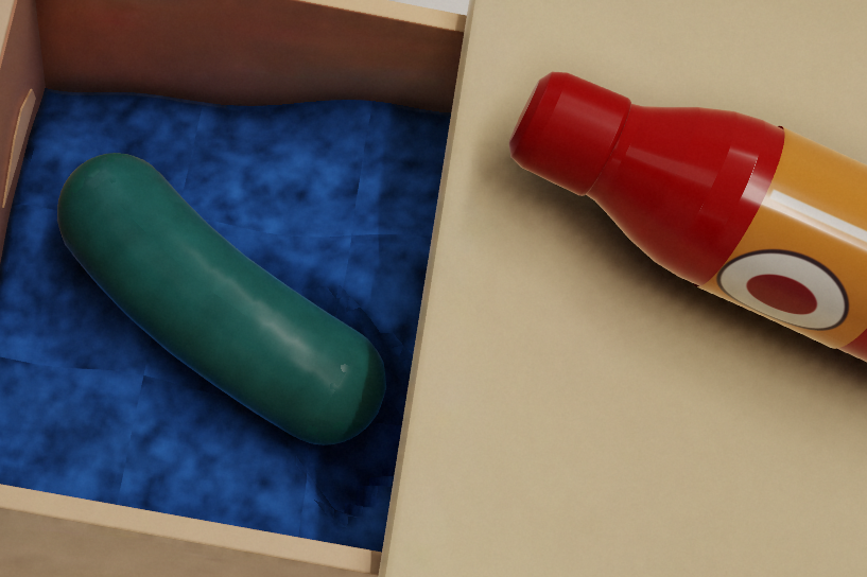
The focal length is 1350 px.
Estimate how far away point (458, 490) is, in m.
0.220
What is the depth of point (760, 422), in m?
0.228
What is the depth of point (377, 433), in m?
0.270
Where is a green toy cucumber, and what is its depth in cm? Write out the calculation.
Pixel: (331, 396)
Edge pixels: (65, 182), (368, 425)
Size in pixels = √((368 - 65)² + (425 - 182)²) = 388 px
True size ≈ 7.4 cm
Depth = focal length · true size / size in pixels = 1350 · 7.4 / 388 = 25.7 cm
